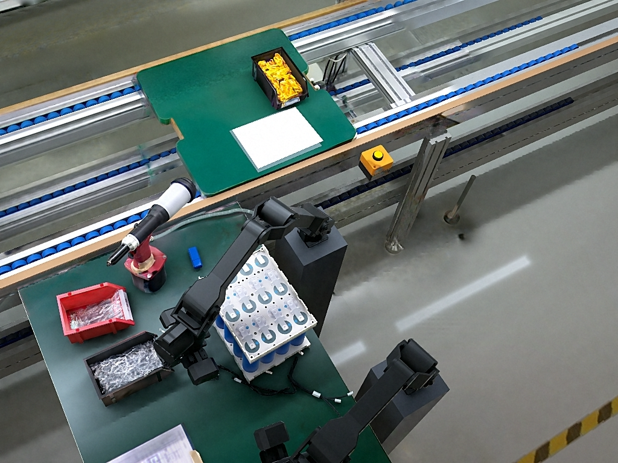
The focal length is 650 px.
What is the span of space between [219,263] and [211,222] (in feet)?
1.45

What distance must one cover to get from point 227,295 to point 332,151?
23.42 inches

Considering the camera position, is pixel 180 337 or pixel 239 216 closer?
pixel 180 337

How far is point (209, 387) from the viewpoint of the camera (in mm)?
1524

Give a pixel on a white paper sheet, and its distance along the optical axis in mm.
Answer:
[285, 124], 1893 mm

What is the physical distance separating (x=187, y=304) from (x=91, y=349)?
0.38 metres

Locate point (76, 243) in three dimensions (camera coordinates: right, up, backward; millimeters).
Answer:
(-595, -30, -1670)

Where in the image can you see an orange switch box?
[381,162]

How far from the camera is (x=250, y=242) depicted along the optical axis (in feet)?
4.37

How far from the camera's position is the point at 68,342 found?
154.5 centimetres

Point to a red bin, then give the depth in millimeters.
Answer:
(107, 291), 1575 millimeters

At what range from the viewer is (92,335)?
60.86 inches

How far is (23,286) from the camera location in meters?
1.61

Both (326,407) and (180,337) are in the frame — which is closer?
(180,337)

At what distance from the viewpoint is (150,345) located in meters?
1.53

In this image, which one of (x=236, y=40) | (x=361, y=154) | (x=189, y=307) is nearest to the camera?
(x=189, y=307)

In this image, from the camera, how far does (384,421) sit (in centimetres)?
166.9

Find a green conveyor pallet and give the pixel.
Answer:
[211, 109]

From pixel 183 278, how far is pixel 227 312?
0.812ft

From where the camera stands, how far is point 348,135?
6.223ft

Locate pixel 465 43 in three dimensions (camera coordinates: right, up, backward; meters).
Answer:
(0.652, 0.783, -2.712)
